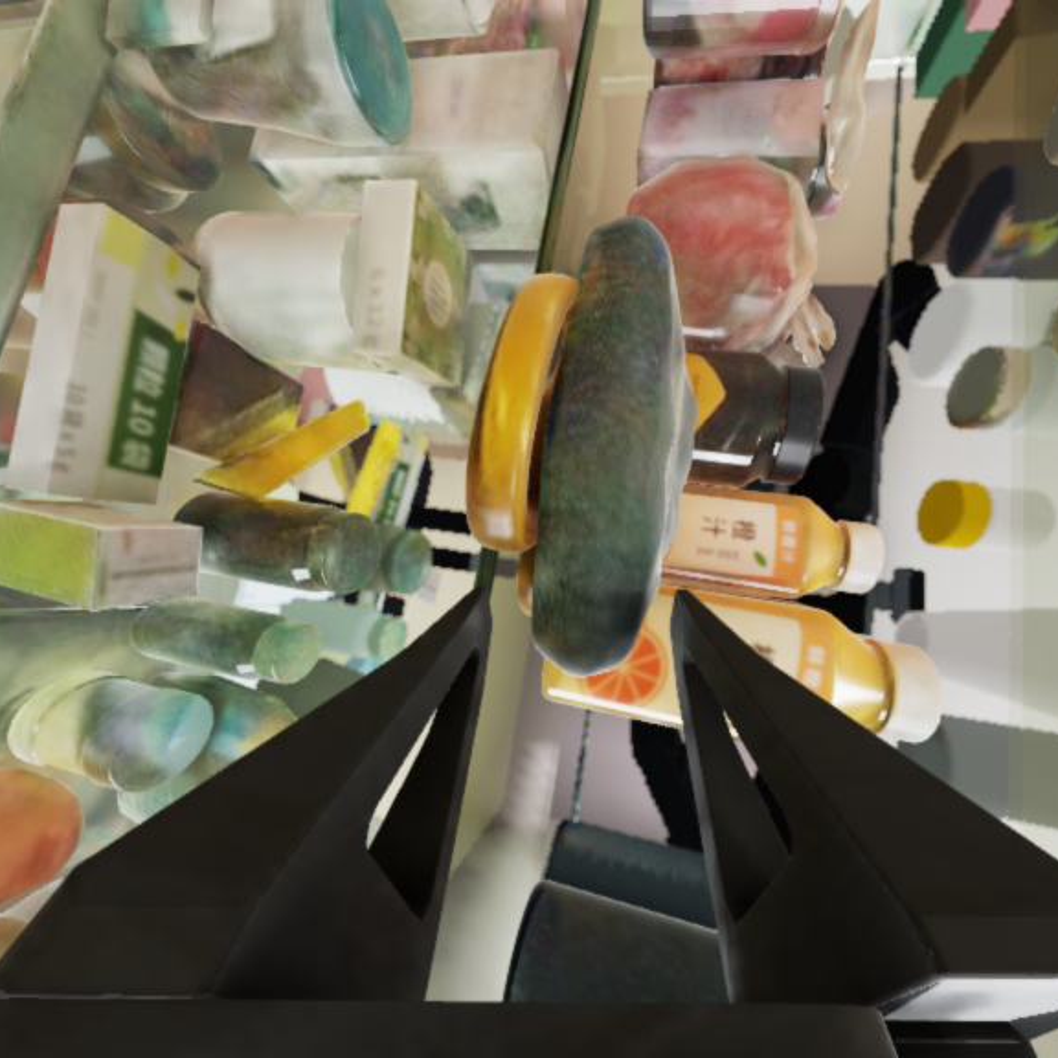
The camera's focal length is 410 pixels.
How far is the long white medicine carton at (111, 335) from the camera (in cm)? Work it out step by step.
Actual size ≈ 14.2 cm
Opposite edges: (79, 497), (134, 224)
Size in the image = √((134 − 79)² + (497 − 224)²) = 278 px
Depth = focal length × actual size / size in the image = 410 × 14.2 / 278 = 20.9 cm
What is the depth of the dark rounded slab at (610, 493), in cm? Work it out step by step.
Actual size ≈ 13.1 cm
Opposite edges: (585, 675), (650, 222)
Size in the image = √((650 − 585)² + (675 − 222)²) = 458 px
Depth = focal length × actual size / size in the image = 410 × 13.1 / 458 = 11.7 cm
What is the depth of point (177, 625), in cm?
25.0
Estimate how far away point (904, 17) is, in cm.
31.8
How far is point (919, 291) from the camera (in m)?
0.282
